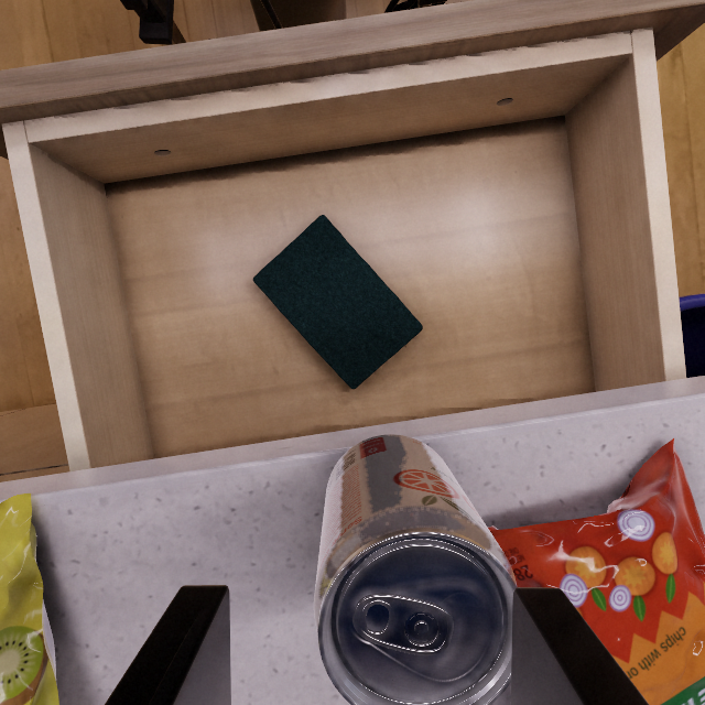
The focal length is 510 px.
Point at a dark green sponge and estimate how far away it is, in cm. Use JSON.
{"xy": [313, 266], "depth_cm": 36.1}
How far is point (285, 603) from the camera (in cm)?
23.9
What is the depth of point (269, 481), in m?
0.23
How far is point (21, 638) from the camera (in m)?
0.21
